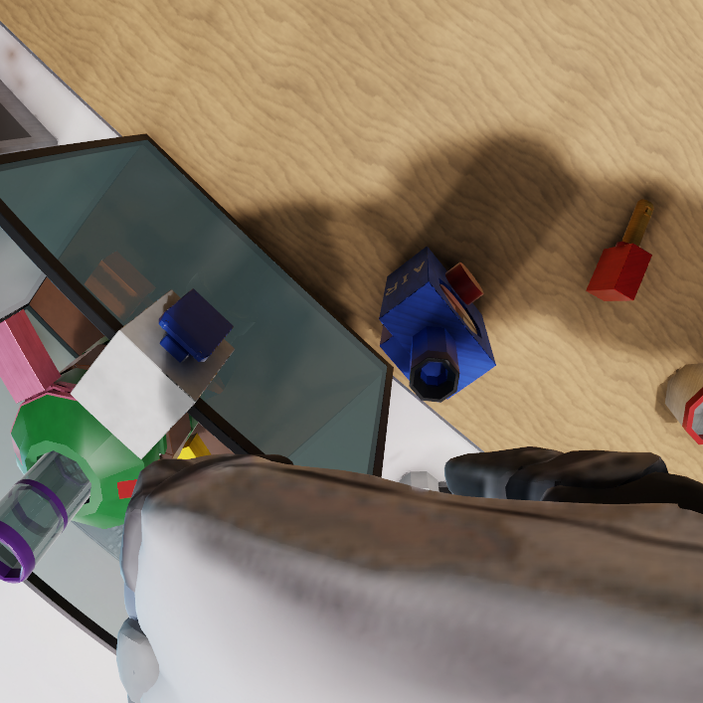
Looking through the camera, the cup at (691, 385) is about 317 mm away.
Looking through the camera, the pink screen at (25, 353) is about 208 mm away.
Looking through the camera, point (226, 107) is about 307 mm away.
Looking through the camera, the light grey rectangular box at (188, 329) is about 192 mm away.
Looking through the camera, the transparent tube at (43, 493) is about 192 mm away.
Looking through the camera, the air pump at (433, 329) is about 264 mm away.
